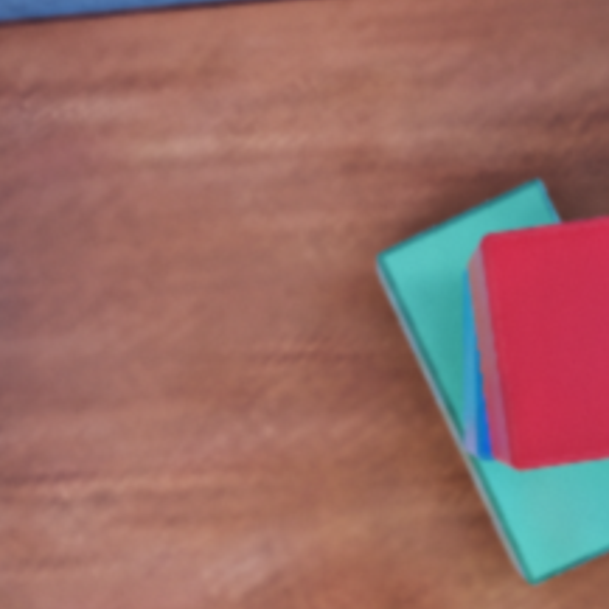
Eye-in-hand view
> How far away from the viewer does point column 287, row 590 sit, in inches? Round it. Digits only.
10
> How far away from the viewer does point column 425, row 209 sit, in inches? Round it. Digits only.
10
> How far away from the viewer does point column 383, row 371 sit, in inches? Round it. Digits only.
10
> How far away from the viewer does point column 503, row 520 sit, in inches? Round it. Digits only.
9
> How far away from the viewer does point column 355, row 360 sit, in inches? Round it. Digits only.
10
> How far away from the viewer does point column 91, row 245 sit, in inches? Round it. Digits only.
10
